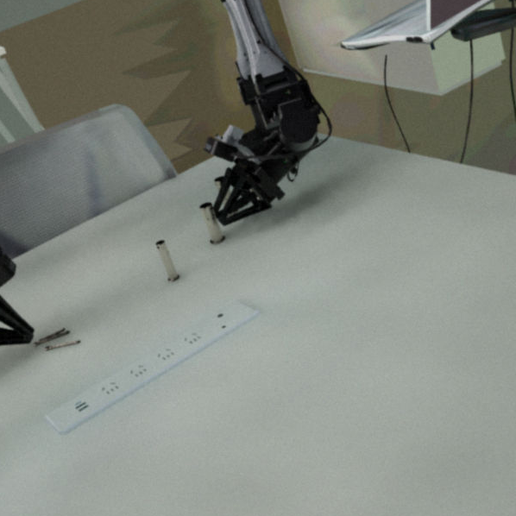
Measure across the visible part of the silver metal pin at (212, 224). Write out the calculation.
Real size ≈ 6.8 cm
Edge pixels: (206, 202), (218, 243)
Size in the image = √((218 − 206)² + (243 − 202)²) = 43 px
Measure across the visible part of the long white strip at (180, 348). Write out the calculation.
Real size ≈ 29.4 cm
Edge pixels: (52, 426), (251, 306)
Size in the image = √((251 − 52)² + (426 − 306)²) = 232 px
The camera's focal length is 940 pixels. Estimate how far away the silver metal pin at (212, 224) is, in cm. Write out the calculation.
Distance = focal length × real size ÷ size in the image = 940 × 6.8 ÷ 43 = 148.7 cm
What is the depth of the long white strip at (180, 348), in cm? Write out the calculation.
Distance = focal length × real size ÷ size in the image = 940 × 29.4 ÷ 232 = 119.1 cm
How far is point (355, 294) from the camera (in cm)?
122.2
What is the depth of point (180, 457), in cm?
101.1
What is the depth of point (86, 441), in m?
1.090
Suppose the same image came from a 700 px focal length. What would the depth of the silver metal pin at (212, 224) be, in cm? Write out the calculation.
Distance = focal length × real size ÷ size in the image = 700 × 6.8 ÷ 43 = 110.7 cm
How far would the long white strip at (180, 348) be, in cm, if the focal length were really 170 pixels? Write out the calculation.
Distance = focal length × real size ÷ size in the image = 170 × 29.4 ÷ 232 = 21.5 cm
